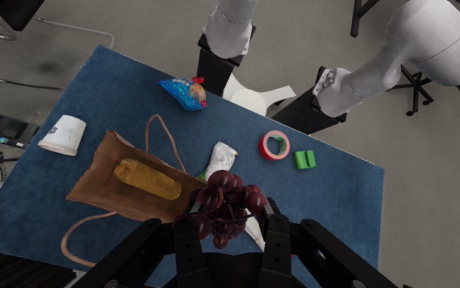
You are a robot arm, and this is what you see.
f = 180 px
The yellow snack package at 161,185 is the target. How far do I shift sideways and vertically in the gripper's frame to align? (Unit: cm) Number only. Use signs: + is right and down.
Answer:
(-17.5, 10.6)
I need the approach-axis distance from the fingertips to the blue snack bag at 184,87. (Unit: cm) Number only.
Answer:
38.7
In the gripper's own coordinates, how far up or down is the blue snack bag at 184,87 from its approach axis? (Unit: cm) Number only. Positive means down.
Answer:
-14.5
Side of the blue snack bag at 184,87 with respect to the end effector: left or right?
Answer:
left
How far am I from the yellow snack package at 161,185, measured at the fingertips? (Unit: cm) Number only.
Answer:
34.3
